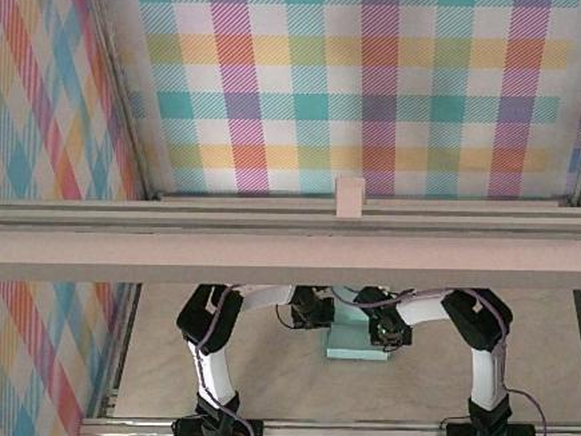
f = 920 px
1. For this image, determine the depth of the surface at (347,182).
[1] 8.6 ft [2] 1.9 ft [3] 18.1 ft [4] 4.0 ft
4
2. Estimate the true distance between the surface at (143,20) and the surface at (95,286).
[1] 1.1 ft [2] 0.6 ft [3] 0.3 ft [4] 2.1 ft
4
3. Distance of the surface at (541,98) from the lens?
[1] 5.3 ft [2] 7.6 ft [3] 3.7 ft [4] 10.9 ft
2
